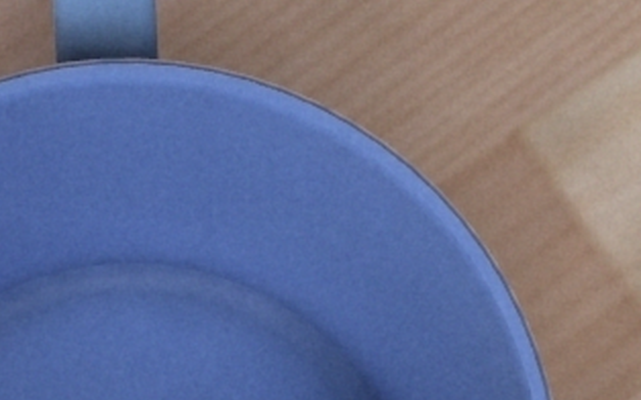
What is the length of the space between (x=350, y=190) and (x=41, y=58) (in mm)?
97

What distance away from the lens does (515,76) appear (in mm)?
592

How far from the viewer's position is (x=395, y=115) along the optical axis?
0.591m

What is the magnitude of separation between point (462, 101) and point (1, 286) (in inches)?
2.49

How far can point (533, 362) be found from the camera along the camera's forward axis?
484 mm

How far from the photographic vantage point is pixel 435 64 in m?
0.592

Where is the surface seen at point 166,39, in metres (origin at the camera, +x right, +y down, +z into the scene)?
(-0.019, -0.020, 0.591)

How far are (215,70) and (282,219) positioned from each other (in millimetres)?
50

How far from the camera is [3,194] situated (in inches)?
20.77

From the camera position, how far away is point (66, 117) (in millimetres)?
499

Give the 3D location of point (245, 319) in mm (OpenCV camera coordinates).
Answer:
(-9, 15, 583)

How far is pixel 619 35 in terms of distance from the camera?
1.946ft

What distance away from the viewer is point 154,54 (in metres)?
0.502

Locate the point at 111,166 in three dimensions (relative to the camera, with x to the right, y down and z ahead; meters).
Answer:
(-0.023, -0.004, 0.526)

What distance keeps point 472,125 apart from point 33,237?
0.065m

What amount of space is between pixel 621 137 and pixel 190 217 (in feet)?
0.222

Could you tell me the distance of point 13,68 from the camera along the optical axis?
1.935 ft
